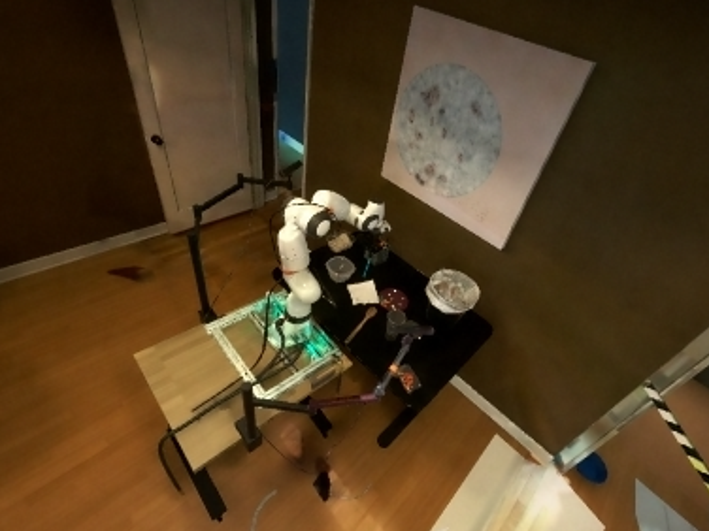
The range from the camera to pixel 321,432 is 2.17 meters.
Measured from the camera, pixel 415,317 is 2.12 meters away.
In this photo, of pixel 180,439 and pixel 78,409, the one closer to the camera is pixel 180,439.
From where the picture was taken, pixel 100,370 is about 2.45 meters away.
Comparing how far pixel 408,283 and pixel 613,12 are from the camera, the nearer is pixel 613,12.
